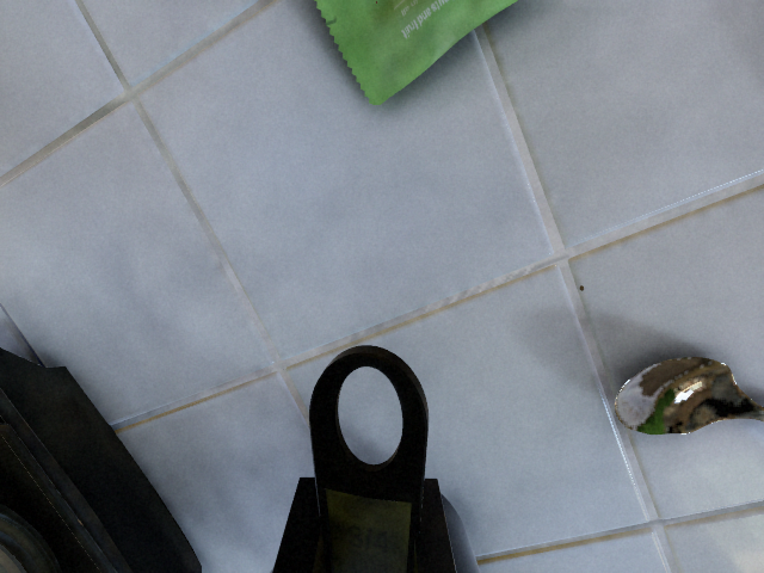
[request] What's the distance from the claw tips to the metal spoon at <696, 382>? Round it.
[reply] About 11 cm
